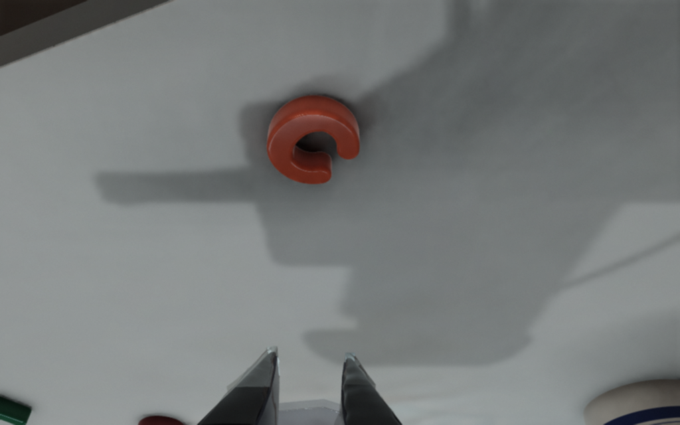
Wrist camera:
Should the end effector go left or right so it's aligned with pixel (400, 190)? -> right
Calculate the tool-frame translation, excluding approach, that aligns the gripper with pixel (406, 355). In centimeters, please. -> 3.4 cm right, 5.8 cm down
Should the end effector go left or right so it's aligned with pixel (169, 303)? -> left
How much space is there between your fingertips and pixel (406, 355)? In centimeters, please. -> ~9.3 cm
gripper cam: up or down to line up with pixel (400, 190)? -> up
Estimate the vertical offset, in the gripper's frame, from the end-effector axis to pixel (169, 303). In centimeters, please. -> 2.4 cm down
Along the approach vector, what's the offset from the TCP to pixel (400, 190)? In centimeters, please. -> ~3.9 cm
